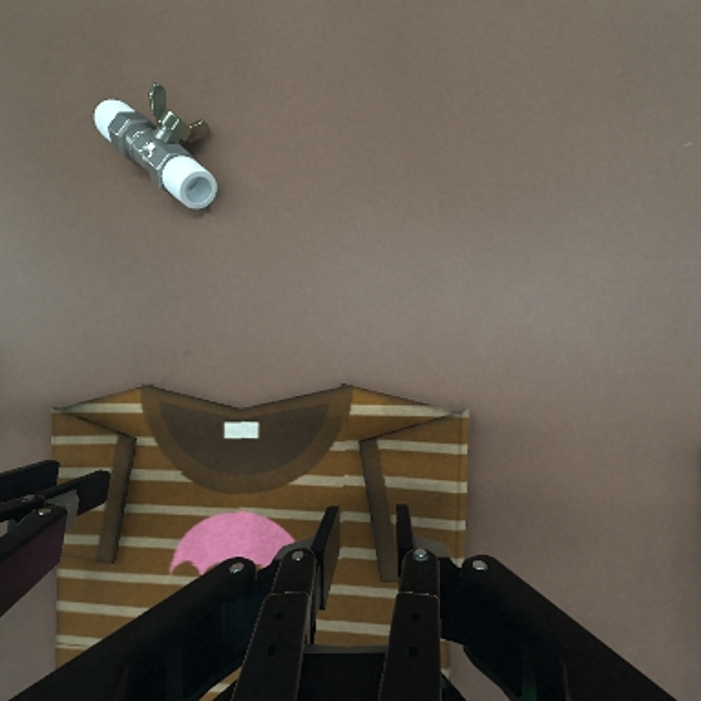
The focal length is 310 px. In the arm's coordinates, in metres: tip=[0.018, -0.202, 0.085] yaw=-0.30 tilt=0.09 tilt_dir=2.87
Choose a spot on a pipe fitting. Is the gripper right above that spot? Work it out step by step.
Pipe fitting: pixel (163, 154)
Where the gripper would land: (384, 472)
Error right in the picture ≈ -0.152 m
Error up in the picture ≈ 0.228 m
Picture right, in the arm's axes = (cos(yaw), sin(yaw)) = (cos(-0.30), sin(-0.30)) = (0.955, -0.296)
Picture up, in the arm's axes = (-sin(yaw), cos(yaw)) = (0.296, 0.955)
Move = error right * picture right + error up * picture up = -0.152 * (0.955, -0.296) + 0.228 * (0.296, 0.955) = (-0.078, 0.263) m
Target = tip + move = (0.018, -0.202) + (-0.078, 0.263) = (-0.060, 0.061) m
Length of the move = sqrt((-0.078)^2 + 0.263^2) = 0.274 m
Lined up (within 0.02 m)? 0.274 >= 0.02, so no
